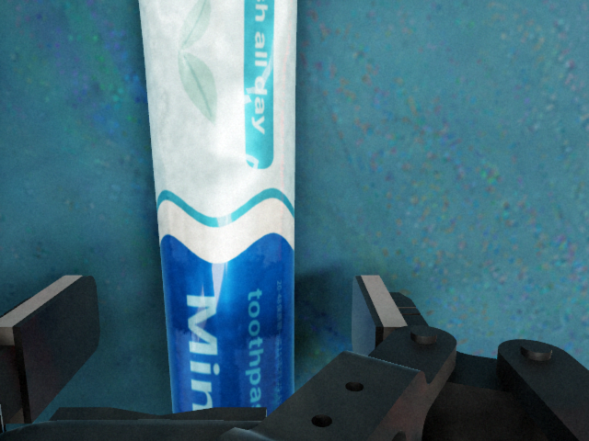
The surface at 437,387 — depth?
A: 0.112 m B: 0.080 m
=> B
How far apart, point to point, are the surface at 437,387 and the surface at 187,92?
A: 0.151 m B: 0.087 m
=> B
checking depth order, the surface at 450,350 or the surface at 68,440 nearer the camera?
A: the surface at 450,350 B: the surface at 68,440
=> B
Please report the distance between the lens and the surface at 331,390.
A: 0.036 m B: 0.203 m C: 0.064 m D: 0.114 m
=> C
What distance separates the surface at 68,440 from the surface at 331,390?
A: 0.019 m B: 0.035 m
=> B
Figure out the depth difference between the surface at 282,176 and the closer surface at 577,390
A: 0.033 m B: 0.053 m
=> B
